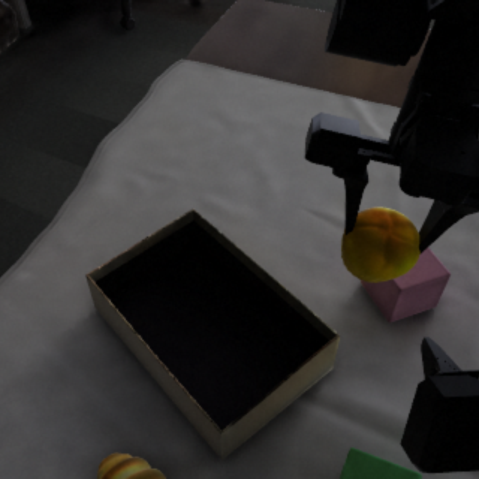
Say the depth of the open rectangular box. Reply in plain English.

Estimated at 66.2 centimeters.

How wide is the open rectangular box? Reply in plain English.

Looks like 16.9 centimeters.

From the image, estimate how long the open rectangular box really is. Reply in plain English.

About 24.8 centimeters, I think.

